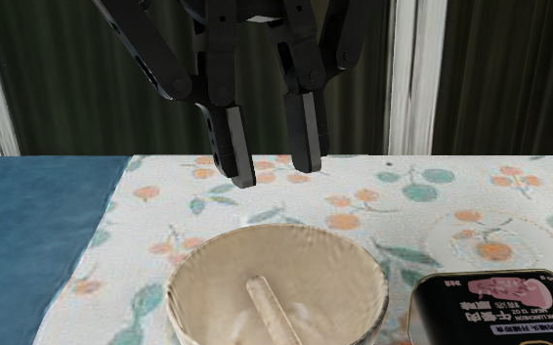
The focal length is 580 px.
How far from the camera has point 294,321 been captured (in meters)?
0.357

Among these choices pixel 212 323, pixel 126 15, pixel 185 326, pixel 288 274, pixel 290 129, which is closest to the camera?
pixel 126 15

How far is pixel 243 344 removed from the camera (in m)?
0.342

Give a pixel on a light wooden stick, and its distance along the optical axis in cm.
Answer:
(281,337), 31.5 cm

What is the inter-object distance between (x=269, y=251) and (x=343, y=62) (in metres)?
0.144

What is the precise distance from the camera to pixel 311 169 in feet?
0.893

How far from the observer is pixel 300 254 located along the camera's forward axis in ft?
1.191

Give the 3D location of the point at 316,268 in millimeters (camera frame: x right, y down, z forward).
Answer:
(25, 59, 361)

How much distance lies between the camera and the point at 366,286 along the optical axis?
0.331 metres

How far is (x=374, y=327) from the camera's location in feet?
0.913

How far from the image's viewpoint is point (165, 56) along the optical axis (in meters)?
0.241

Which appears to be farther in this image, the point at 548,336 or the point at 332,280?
the point at 332,280

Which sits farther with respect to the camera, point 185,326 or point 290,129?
point 185,326

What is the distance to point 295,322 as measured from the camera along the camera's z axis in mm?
356

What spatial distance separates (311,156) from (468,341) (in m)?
0.126

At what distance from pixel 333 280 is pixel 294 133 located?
11.6 cm

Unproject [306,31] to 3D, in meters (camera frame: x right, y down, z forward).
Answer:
(0.013, -0.061, 0.255)
